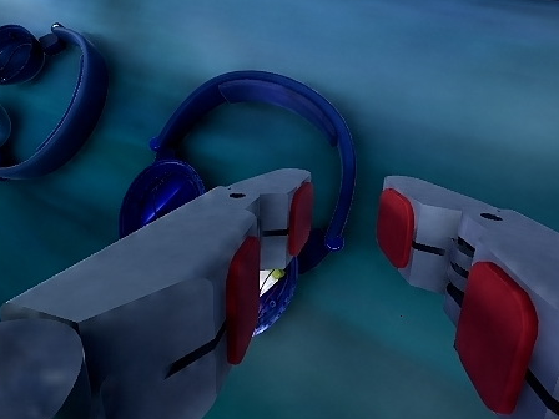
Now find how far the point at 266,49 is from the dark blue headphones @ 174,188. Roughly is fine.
15 cm

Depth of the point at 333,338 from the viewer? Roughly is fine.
20 cm

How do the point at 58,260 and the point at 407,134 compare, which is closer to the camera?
The point at 407,134

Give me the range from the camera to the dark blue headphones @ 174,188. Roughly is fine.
23 cm

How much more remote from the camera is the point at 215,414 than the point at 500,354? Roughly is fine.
14 cm

